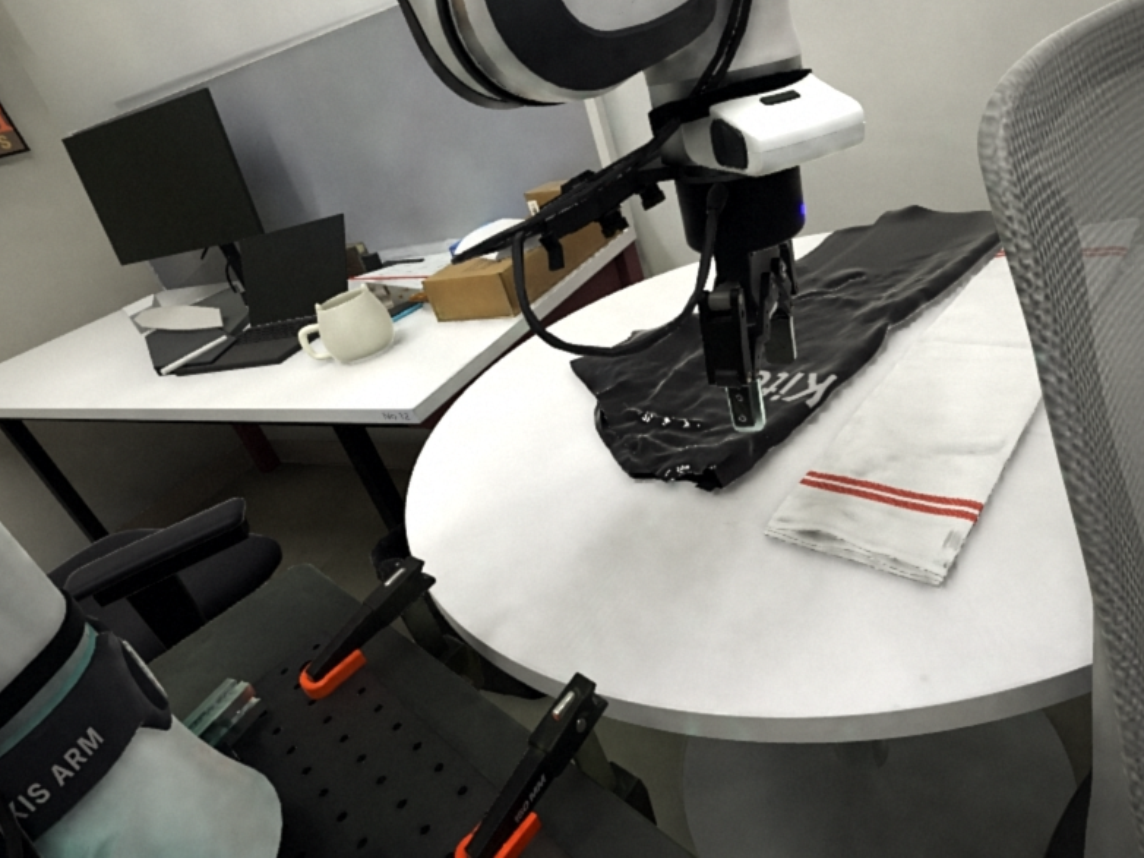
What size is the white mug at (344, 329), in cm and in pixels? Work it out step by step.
Real size ~ 16.2 cm
Opposite edges: (303, 348), (387, 310)
Size in the image = sqrt((387 - 303)**2 + (348 - 310)**2) = 92 px
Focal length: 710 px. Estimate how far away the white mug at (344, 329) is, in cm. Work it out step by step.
Distance = focal length * real size / size in the image = 710 * 16.2 / 92 = 125.0 cm
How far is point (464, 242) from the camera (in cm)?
144.0
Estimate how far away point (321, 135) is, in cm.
176.8
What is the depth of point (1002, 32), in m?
1.14
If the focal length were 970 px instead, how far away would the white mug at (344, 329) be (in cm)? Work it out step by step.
Distance = focal length * real size / size in the image = 970 * 16.2 / 92 = 170.8 cm
